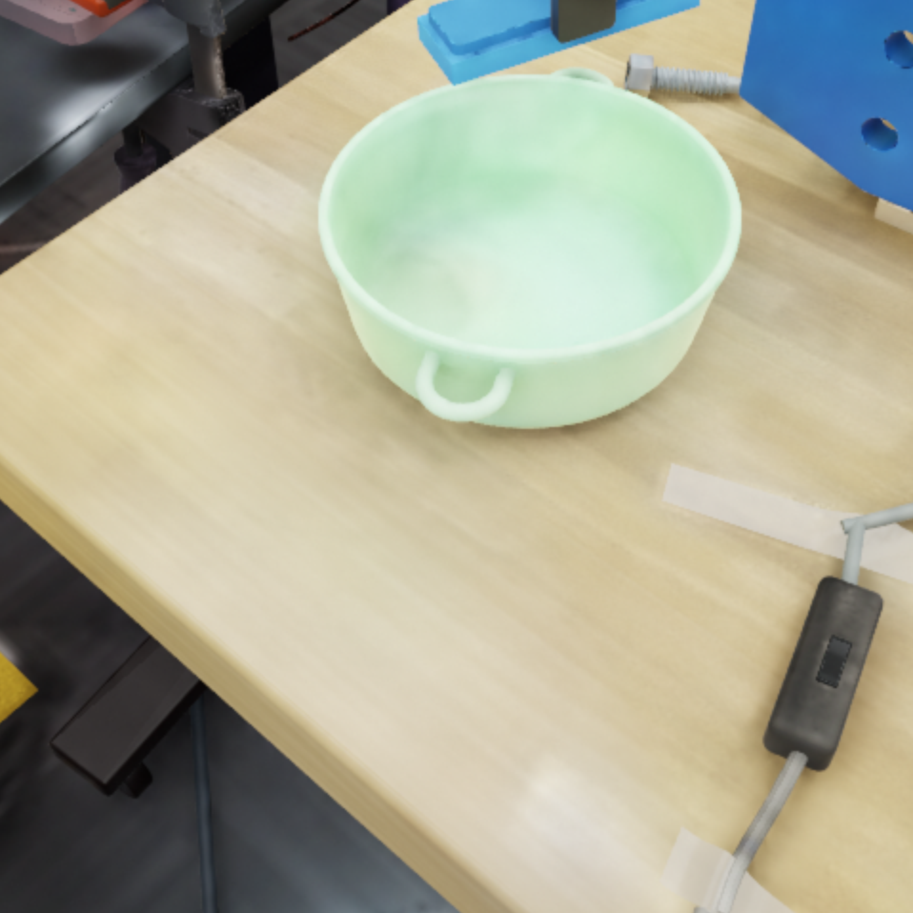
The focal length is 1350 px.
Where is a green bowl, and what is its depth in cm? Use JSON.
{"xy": [488, 237], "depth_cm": 56.3}
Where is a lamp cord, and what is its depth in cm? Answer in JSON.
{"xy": [892, 517], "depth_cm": 45.2}
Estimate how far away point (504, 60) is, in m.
0.466
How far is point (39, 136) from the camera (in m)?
0.627
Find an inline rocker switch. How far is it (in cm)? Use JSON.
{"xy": [822, 643], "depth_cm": 41.3}
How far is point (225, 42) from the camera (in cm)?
69.1
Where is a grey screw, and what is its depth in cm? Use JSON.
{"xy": [687, 81], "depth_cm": 61.4}
